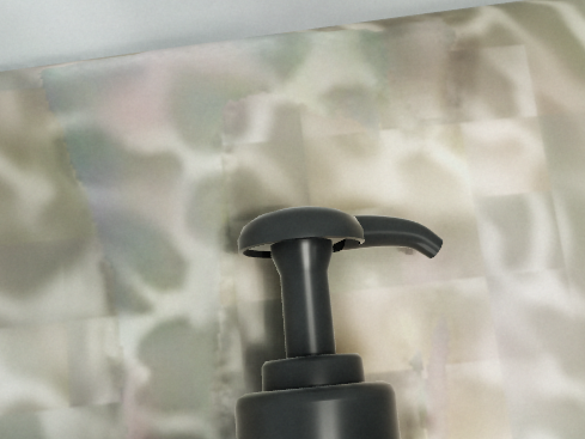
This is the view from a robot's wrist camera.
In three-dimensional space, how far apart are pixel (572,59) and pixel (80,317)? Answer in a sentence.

It comes to 12.6 centimetres.

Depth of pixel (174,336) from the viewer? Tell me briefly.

Close to 18.9 centimetres.

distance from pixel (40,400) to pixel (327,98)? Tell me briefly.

About 9.0 centimetres.

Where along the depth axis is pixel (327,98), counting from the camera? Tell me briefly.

20.4 centimetres.

